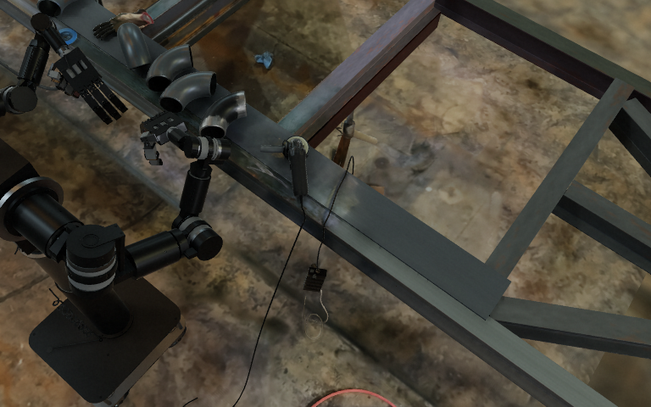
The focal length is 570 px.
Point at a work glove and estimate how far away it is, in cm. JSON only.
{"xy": [102, 33], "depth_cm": 270.5}
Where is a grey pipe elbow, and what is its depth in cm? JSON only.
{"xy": [173, 98], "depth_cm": 252.9}
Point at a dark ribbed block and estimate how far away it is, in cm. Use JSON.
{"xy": [309, 283], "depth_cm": 268.2}
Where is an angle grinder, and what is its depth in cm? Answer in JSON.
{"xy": [292, 146], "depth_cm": 234.3}
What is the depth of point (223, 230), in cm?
358.1
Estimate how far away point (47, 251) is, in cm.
158.9
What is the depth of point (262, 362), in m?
3.181
